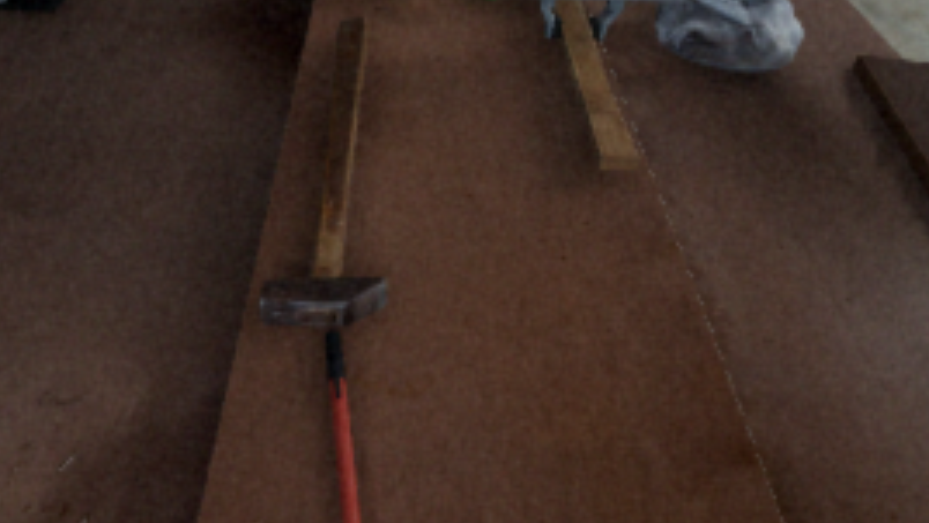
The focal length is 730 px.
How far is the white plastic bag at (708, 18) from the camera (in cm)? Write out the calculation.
Physical size: about 16.2 cm
Edges: (655, 11), (803, 32)
Size in the image = sqrt((803 - 655)^2 + (32 - 11)^2) = 149 px
Depth = focal length * physical size / size in the image = 730 * 16.2 / 149 = 79.4 cm
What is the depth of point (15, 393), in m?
0.456
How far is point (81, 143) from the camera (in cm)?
64.6
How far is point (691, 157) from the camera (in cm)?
68.3
